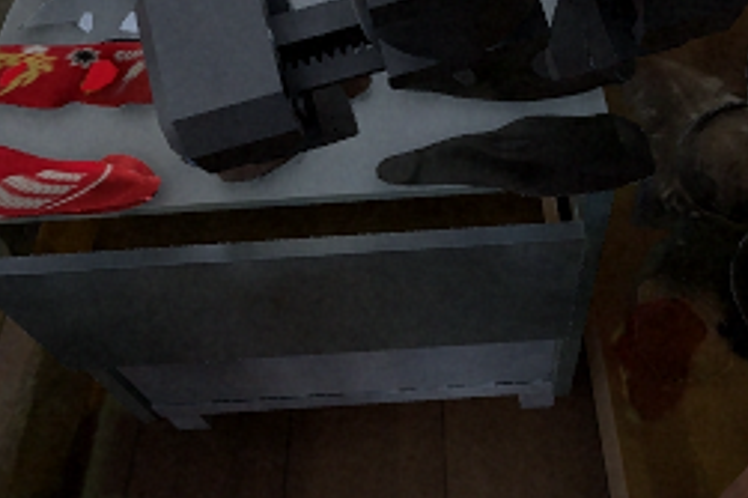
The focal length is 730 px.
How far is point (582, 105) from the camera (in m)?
0.472
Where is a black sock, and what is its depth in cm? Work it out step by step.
Location: (561, 171)
Edge pixels: (400, 155), (651, 155)
Span in the image = 651 - 400 = 251 px
Real span ≈ 15.2 cm
Depth = focal length · real span / span in the image = 730 · 15.2 / 251 = 44.2 cm
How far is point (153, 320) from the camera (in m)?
0.502
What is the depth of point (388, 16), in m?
0.174
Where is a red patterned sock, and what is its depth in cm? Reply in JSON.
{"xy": [49, 186], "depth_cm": 44.0}
